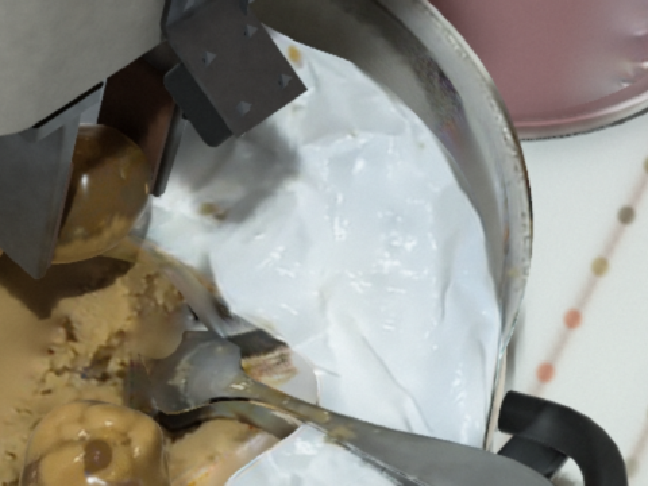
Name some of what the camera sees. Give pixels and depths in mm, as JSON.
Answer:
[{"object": "metal utensil", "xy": [207, 375], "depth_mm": 918}]

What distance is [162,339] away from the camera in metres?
0.938

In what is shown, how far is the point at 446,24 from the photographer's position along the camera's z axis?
0.928m

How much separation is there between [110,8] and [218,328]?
16.4cm

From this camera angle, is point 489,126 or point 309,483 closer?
point 309,483

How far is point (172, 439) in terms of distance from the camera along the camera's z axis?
0.926 metres

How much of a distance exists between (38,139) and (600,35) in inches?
10.98

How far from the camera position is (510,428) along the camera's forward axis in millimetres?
876

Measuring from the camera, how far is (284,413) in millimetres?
925

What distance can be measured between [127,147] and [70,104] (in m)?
0.084

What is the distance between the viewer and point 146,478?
2.912ft

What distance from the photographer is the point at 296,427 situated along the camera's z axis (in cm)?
92.3

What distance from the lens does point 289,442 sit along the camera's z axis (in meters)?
0.874

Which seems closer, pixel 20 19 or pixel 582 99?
pixel 20 19

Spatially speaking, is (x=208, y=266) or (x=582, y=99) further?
(x=582, y=99)

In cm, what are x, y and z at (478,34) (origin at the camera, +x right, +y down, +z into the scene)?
(5.2, -7.0, 103.5)

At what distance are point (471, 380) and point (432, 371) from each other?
0.039 feet

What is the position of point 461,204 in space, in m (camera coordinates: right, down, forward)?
(0.040, -0.011, 0.898)
